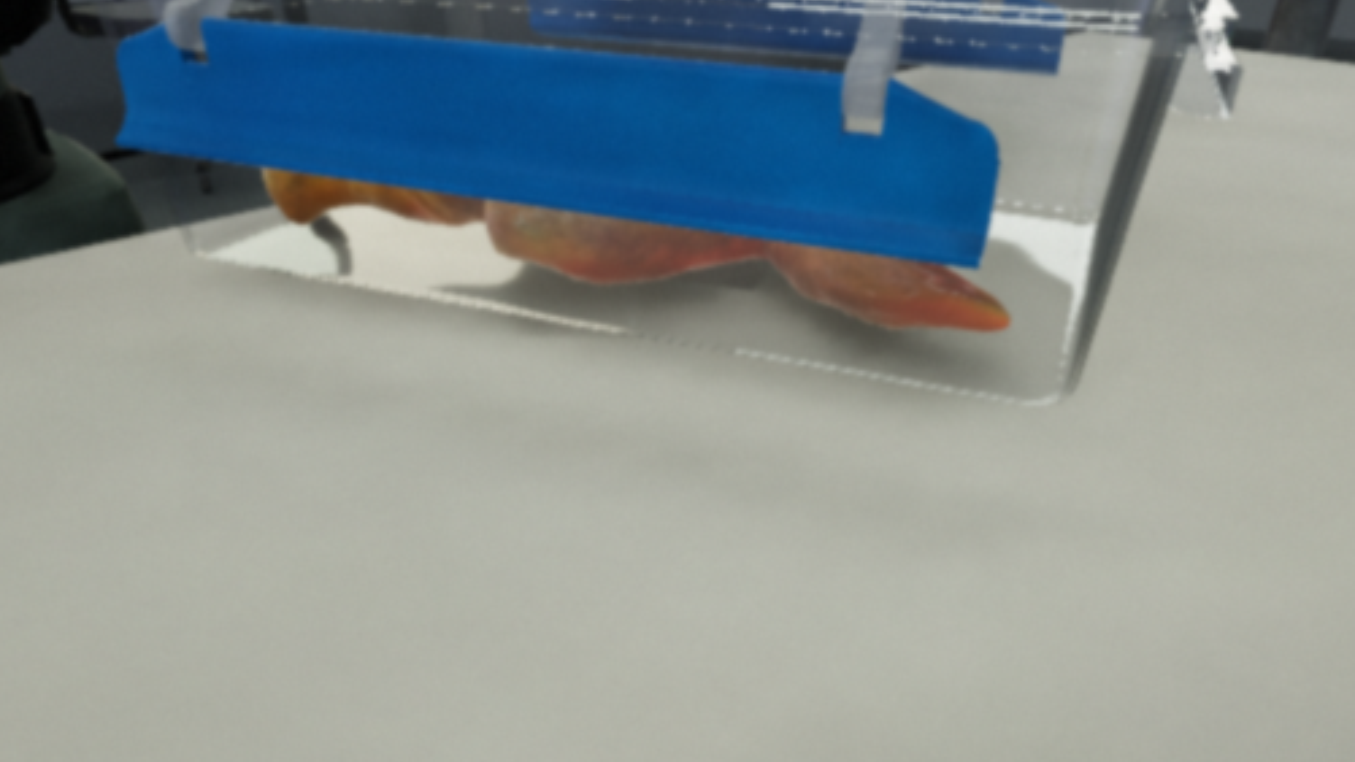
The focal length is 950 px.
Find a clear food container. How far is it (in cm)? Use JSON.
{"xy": [612, 139], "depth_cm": 13.9}
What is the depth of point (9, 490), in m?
0.13
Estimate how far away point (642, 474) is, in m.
0.14
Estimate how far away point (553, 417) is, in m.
0.15
